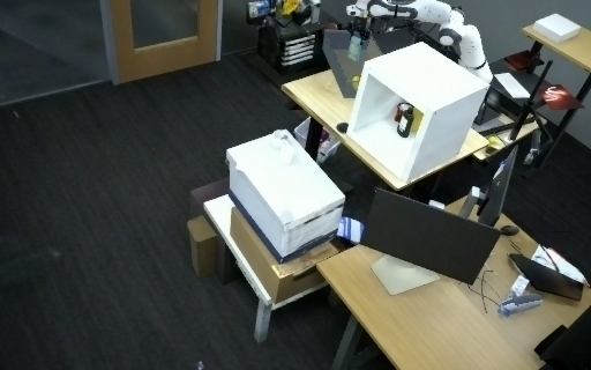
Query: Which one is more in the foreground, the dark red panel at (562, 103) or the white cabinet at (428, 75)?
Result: The white cabinet sits closer.
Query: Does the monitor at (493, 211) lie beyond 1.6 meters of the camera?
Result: Yes.
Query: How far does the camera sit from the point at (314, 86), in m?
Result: About 2.94 meters from the camera.
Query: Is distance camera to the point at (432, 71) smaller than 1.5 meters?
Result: No.
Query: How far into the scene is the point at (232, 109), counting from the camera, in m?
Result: Somewhere near 4.38 meters.
